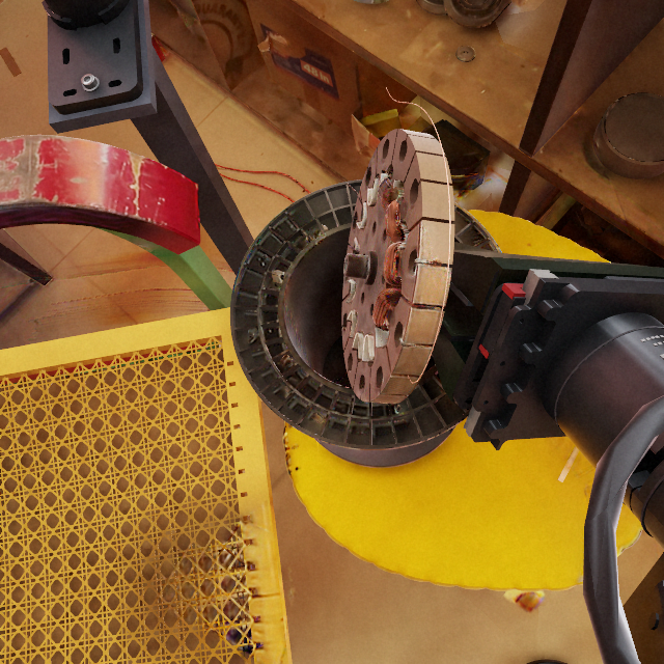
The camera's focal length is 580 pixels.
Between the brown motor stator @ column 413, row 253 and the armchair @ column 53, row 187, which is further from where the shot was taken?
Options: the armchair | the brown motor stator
the armchair
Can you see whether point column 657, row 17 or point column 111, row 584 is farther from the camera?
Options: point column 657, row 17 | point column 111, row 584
point column 657, row 17
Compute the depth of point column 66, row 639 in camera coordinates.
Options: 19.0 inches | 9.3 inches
19.0 inches
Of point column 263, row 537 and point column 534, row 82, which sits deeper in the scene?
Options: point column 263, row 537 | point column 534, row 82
point column 534, row 82
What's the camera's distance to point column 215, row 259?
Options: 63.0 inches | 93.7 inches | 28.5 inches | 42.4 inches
42.4 inches
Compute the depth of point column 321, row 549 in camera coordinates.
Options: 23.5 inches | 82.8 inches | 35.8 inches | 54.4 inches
35.8 inches
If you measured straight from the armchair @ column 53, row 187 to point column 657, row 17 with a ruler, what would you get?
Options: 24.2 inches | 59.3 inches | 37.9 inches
24.2 inches
